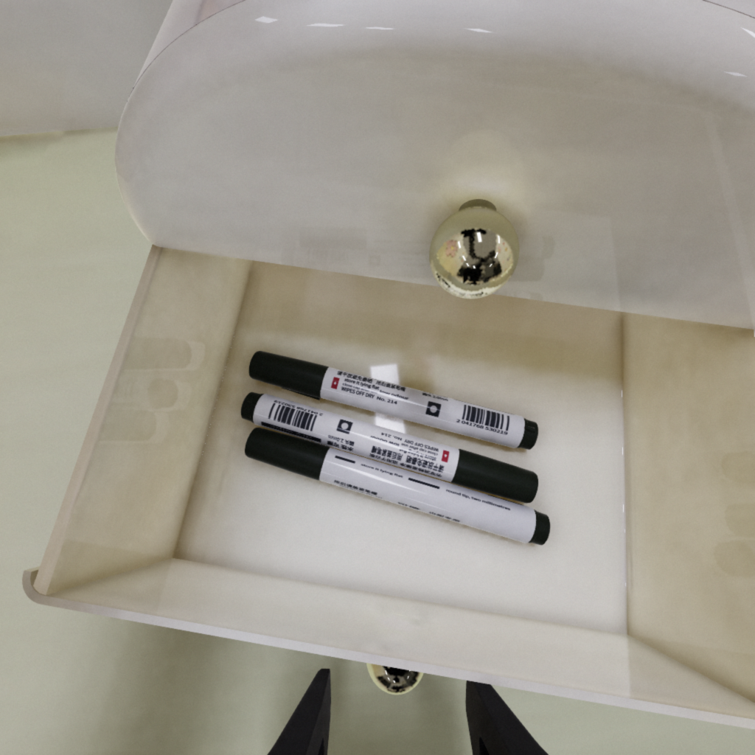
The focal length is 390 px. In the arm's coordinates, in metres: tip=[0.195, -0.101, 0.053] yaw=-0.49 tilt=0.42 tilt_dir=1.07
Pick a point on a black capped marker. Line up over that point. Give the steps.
Black capped marker: at (415, 448)
Going straight down, the gripper lands at: (396, 663)
Error right in the picture ≈ 0.011 m
Error up in the picture ≈ 0.073 m
Picture right, in the arm's axes = (cos(yaw), sin(yaw)) = (cos(-0.49), sin(-0.49)) = (0.882, -0.471)
Picture up, in the arm's axes = (-sin(yaw), cos(yaw)) = (0.471, 0.882)
Move = error right × picture right + error up × picture up = 0.011 × (0.882, -0.471) + 0.073 × (0.471, 0.882) = (0.044, 0.059) m
Target = tip + move = (0.195, -0.101) + (0.044, 0.059) = (0.239, -0.042) m
Distance to move = √(0.044² + 0.059²) = 0.074 m
Lined up before moving (within 0.02 m)? 0.074 ≥ 0.02, so no
